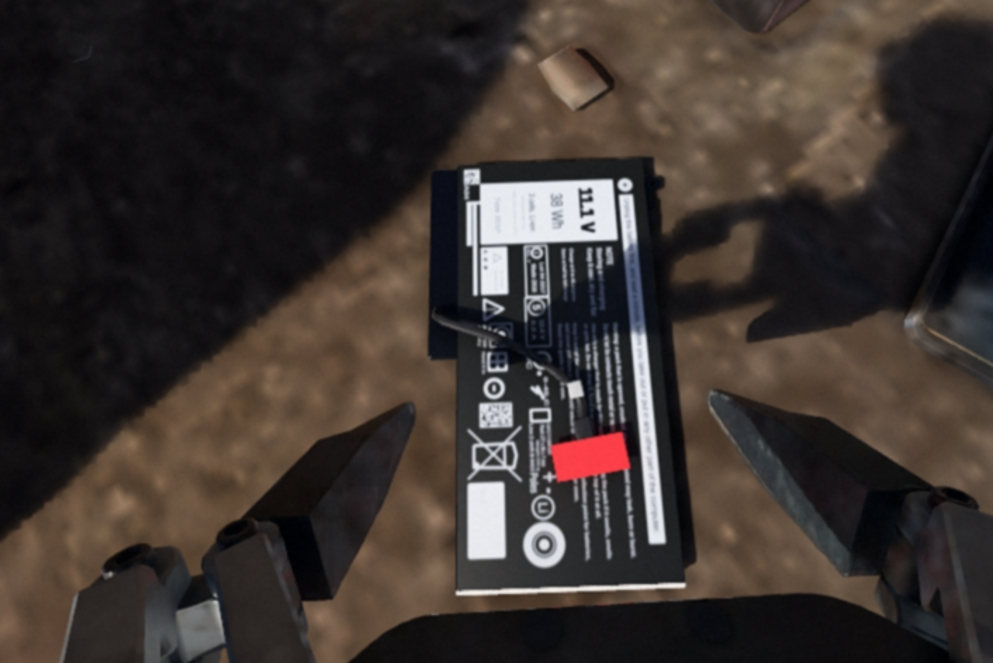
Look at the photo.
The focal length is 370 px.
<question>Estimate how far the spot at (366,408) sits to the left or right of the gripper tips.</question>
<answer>0.079 m to the left</answer>
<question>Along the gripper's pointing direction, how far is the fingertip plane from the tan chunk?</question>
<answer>Around 0.079 m</answer>
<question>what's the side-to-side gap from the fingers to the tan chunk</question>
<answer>0.009 m to the right</answer>
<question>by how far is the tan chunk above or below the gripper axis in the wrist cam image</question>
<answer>0.125 m up</answer>
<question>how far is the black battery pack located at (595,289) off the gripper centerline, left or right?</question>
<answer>0.018 m to the right</answer>
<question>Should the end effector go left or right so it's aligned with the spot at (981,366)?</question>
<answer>Right</answer>
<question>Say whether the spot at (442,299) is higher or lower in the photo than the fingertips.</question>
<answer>Higher</answer>
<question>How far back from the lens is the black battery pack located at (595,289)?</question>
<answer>Around 0.155 m</answer>
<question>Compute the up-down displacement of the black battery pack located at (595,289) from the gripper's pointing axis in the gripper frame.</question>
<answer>0.032 m up</answer>
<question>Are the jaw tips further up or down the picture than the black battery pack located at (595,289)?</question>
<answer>Down</answer>
